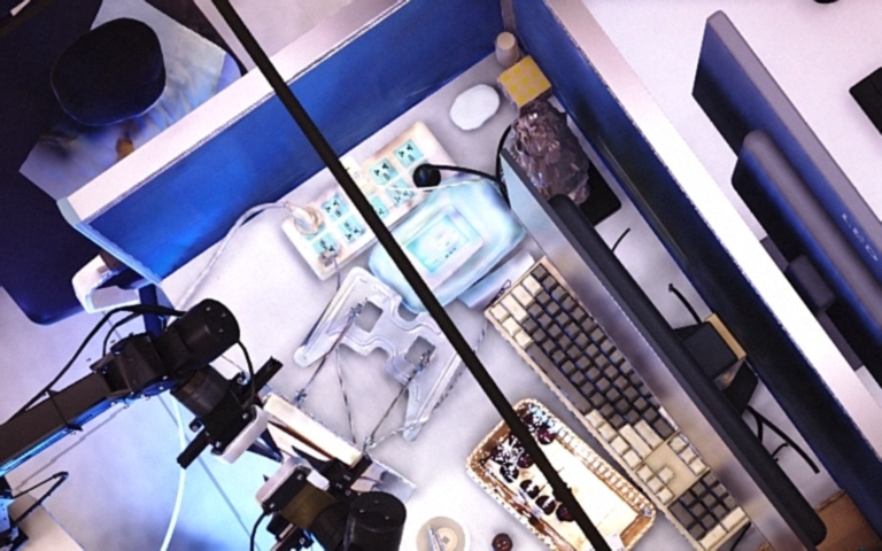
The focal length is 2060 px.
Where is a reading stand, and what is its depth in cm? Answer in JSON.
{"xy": [384, 333], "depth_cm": 274.5}
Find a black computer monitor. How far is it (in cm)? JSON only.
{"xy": [671, 371], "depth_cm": 222.7}
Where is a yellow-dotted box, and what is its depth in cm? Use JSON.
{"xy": [518, 82], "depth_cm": 276.7}
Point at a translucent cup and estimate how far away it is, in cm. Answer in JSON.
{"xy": [420, 538], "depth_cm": 273.0}
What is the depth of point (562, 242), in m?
2.33
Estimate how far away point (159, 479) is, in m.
3.54
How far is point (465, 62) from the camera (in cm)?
279.9
